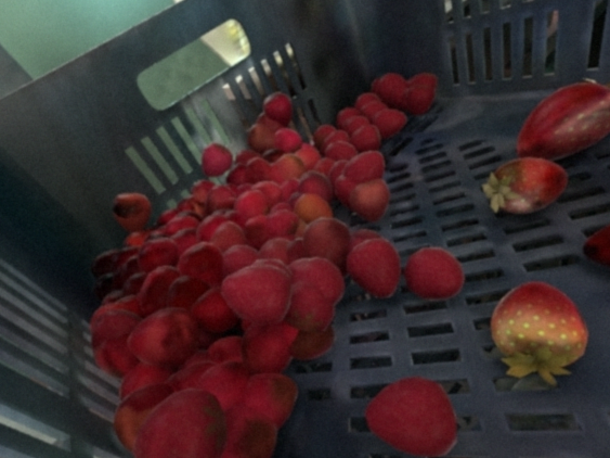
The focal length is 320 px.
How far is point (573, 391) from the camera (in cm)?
11.4
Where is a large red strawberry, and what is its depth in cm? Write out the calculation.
Location: (559, 118)
Edge pixels: (553, 92), (589, 146)
Span in the image = √((589 − 553)² + (146 − 92)²) = 65 px
Physical span ≈ 3.7 cm
Distance from the camera = focal length × physical span ÷ span in the image = 320 × 3.7 ÷ 65 = 18.2 cm
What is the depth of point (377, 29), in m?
0.320
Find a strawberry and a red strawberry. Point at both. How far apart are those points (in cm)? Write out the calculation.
Strawberry: at (522, 315), depth ≈ 11.2 cm
Red strawberry: at (515, 178), depth ≈ 16.3 cm
Offset across the image ≈ 7.0 cm
Depth offset = 16.3 − 11.2 = 5.1 cm
Straight-line distance = √(offset across the image² + depth offset²) = √(7.0² + 5.1²) = 8.7 cm
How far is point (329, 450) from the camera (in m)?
0.132
